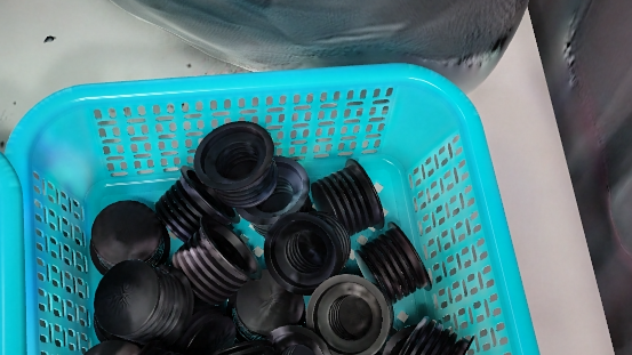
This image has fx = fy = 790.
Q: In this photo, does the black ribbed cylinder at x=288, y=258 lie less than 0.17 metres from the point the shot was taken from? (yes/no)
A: no
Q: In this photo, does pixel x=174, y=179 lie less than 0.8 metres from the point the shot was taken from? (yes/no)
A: yes
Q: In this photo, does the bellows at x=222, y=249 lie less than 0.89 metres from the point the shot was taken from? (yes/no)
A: yes
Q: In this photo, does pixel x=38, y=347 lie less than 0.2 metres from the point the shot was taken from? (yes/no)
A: no
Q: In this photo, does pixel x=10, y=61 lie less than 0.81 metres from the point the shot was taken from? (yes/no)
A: yes
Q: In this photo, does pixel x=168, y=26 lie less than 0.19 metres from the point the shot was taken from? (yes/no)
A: no
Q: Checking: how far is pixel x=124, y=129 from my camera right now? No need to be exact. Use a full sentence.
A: Along the camera's viewing axis, pixel x=124, y=129 is 0.36 metres out.
